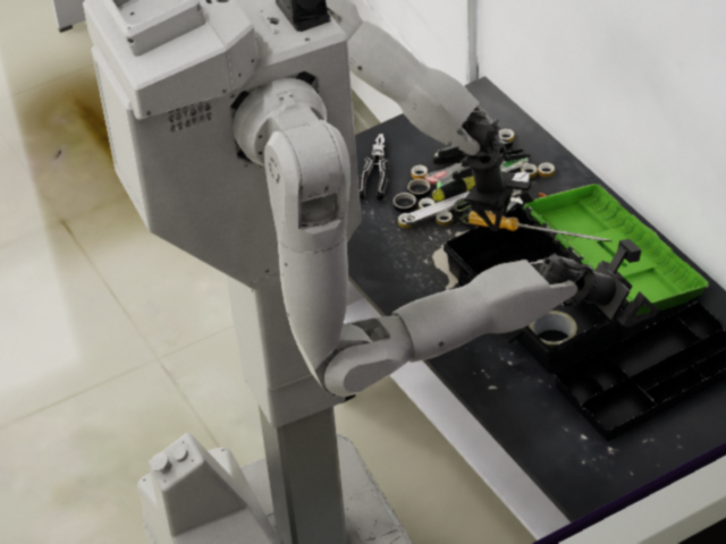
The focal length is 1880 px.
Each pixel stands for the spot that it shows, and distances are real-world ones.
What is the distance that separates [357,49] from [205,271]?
1.466 m

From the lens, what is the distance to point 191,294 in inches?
194.40

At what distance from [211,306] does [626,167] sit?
4.489 feet

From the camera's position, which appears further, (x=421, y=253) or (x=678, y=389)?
(x=421, y=253)

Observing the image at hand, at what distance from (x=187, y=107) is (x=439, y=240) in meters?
1.066

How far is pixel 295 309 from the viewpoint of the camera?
124.03 inches

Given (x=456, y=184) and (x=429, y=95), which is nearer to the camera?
(x=429, y=95)

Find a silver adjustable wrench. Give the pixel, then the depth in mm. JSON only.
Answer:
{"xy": [448, 204], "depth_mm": 4017}

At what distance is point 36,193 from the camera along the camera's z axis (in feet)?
17.243

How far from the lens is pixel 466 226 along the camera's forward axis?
3990mm

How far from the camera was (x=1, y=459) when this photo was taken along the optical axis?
4.570m

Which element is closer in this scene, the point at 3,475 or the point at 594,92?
the point at 594,92

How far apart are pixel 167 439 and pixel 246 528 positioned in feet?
2.701

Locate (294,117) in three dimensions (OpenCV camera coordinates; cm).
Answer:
(-11.0, -24.9, 302.4)

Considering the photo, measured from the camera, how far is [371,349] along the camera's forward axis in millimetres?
3250

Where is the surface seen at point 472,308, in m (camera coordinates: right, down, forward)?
(0.193, 0.065, 3.317)

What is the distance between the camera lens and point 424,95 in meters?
3.646

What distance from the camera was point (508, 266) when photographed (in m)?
3.387

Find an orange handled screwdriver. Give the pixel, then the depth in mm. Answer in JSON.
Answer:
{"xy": [514, 224], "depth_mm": 3798}

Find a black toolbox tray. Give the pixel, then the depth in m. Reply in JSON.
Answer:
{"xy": [627, 396], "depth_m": 3.628}
